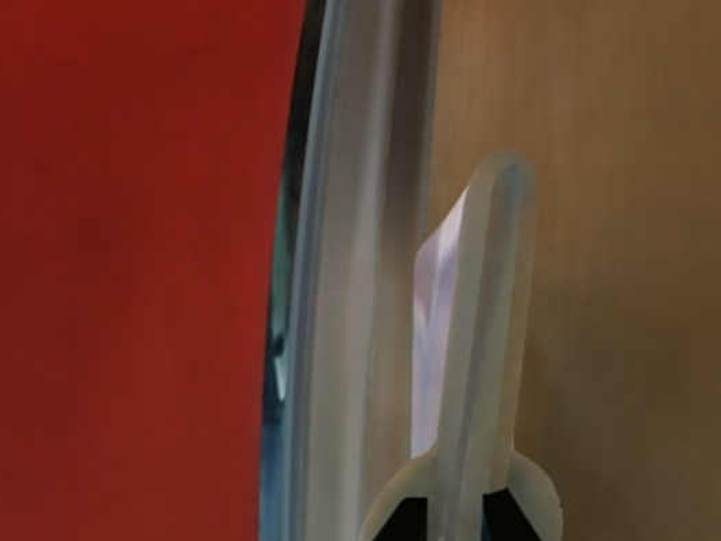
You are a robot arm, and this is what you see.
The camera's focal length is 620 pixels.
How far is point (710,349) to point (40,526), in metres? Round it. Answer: about 0.36 metres
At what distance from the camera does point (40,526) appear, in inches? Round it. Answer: about 12 inches
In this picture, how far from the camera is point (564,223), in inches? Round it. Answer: about 9 inches
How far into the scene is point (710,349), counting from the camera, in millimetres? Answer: about 164 millimetres
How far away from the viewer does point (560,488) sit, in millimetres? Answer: about 221 millimetres
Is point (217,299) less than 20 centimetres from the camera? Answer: nope
